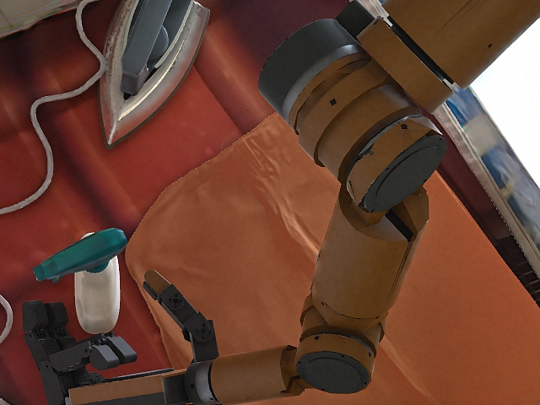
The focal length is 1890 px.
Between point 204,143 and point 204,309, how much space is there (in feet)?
0.648

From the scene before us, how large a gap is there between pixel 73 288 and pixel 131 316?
0.073 meters

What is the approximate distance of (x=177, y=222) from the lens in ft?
7.063

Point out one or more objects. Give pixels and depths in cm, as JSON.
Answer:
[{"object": "white iron cord", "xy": [36, 125], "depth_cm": 216.9}]

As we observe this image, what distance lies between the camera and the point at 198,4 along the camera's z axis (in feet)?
7.227

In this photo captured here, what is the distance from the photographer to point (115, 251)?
192.8 cm

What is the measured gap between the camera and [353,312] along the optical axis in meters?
1.801

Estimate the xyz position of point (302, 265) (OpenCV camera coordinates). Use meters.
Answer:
(0.037, 0.072, 2.149)

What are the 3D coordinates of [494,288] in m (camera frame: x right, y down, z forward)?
(0.257, 0.098, 2.157)

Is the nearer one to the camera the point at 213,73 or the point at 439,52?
the point at 439,52

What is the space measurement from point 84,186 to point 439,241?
41.1 cm

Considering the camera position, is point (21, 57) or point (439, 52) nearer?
point (439, 52)

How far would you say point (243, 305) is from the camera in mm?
2132

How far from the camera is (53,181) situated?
7.082ft

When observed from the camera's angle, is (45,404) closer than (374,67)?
No

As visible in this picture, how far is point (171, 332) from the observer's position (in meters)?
2.119

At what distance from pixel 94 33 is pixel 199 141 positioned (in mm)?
179

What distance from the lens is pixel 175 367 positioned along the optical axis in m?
2.108
